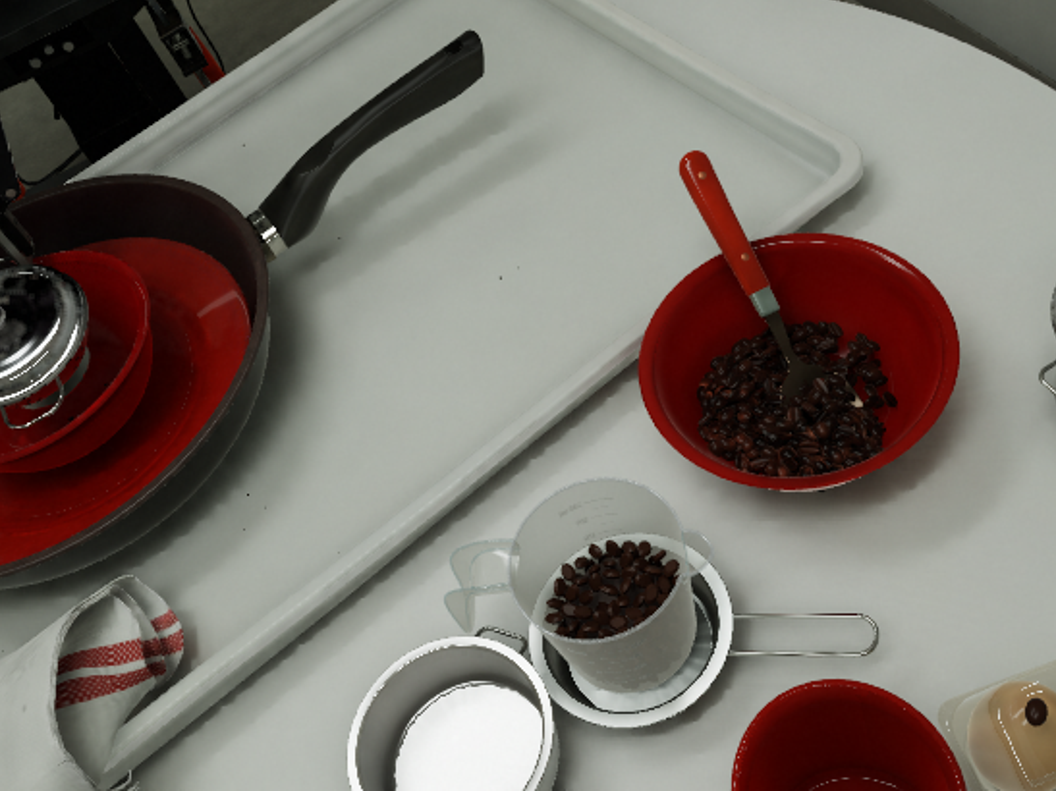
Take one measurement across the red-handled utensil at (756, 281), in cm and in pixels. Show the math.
Physical size ~ 14.1 cm
Edges: (699, 150), (802, 385)
Size in pixels = sqrt((802 - 699)**2 + (385 - 150)**2) = 257 px
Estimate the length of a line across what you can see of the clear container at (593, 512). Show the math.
Physical size ~ 9.8 cm
Edges: (505, 538), (696, 617)
Size in pixels = sqrt((696 - 505)**2 + (617 - 538)**2) = 207 px
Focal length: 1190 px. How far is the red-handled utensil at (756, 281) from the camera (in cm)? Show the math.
Distance = focal length * physical size / size in pixels = 1190 * 14.1 / 257 = 65.3 cm
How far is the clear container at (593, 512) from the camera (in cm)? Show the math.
Distance = focal length * physical size / size in pixels = 1190 * 9.8 / 207 = 56.3 cm
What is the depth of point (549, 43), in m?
0.895
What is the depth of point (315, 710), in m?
0.619
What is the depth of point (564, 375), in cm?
70.8
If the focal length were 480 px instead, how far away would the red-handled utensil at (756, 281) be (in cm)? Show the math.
Distance = focal length * physical size / size in pixels = 480 * 14.1 / 257 = 26.3 cm
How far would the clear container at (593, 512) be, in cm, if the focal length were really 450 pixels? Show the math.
Distance = focal length * physical size / size in pixels = 450 * 9.8 / 207 = 21.3 cm
